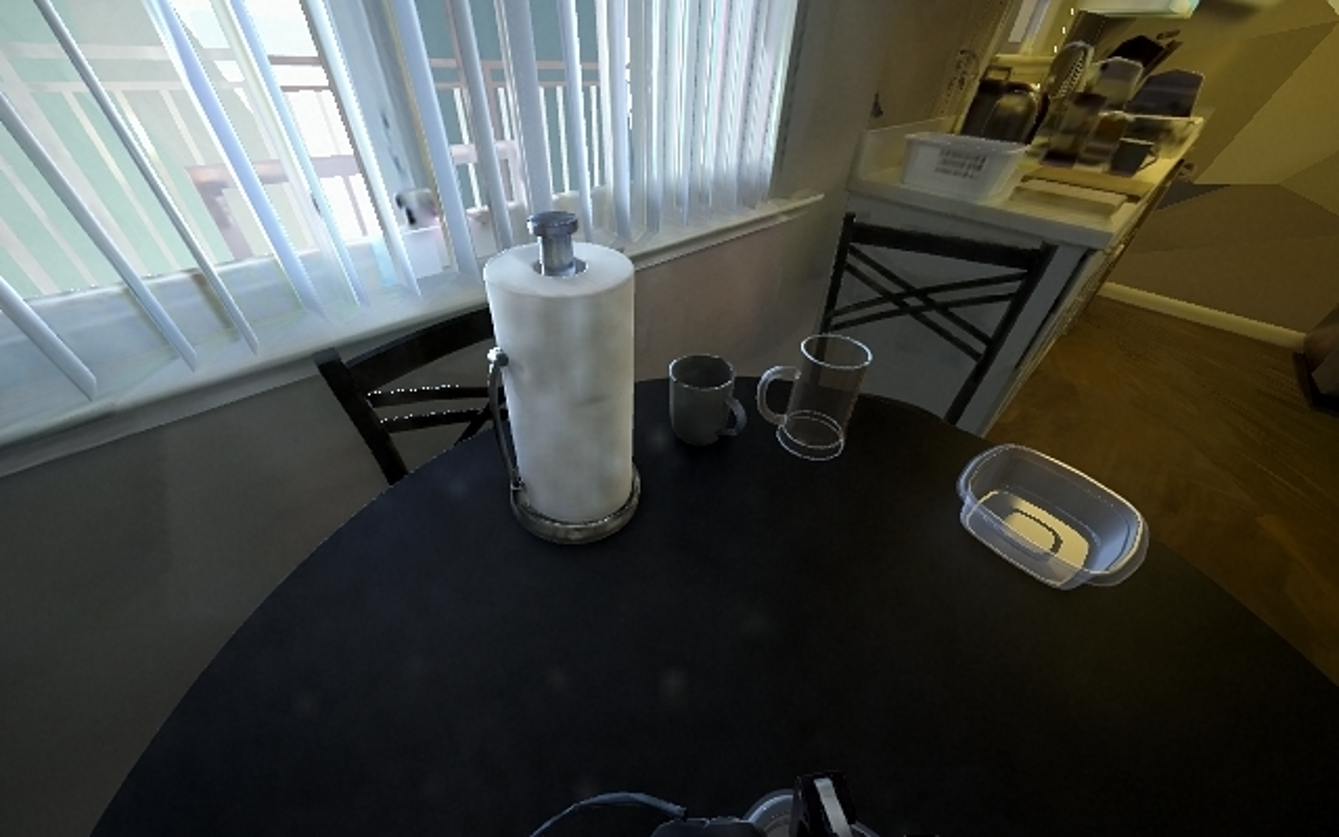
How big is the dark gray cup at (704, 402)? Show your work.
Physical span ≈ 12.7 cm
Edge pixels: (693, 353), (713, 441)
Apparent span = √((713 − 693)² + (441 − 353)²) = 90 px
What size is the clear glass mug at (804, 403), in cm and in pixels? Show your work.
Physical span ≈ 17.0 cm
Edge pixels: (789, 451), (827, 334)
Apparent span = √((827 − 789)² + (451 − 334)²) = 123 px
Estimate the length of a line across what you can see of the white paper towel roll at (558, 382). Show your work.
Physical span ≈ 12.4 cm
Edge pixels: (504, 382), (633, 382)
Apparent span = 633 − 504 = 129 px
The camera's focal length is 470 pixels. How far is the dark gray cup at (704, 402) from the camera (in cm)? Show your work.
Distance from the camera = focal length × physical span ÷ apparent span = 470 × 12.7 ÷ 90 = 66.3 cm
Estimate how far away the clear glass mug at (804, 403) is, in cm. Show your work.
Distance from the camera = focal length × physical span ÷ apparent span = 470 × 17.0 ÷ 123 = 65.0 cm
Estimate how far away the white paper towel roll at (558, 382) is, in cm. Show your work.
Distance from the camera = focal length × physical span ÷ apparent span = 470 × 12.4 ÷ 129 = 45.2 cm
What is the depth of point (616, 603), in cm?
48.1
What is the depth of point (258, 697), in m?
0.40
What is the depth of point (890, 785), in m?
0.37
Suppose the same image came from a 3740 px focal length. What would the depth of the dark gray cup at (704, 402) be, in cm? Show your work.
Distance from the camera = focal length × physical span ÷ apparent span = 3740 × 12.7 ÷ 90 = 527.8 cm
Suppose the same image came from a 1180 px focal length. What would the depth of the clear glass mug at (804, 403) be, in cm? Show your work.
Distance from the camera = focal length × physical span ÷ apparent span = 1180 × 17.0 ÷ 123 = 163.1 cm
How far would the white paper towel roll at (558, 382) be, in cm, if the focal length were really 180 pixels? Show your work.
Distance from the camera = focal length × physical span ÷ apparent span = 180 × 12.4 ÷ 129 = 17.3 cm
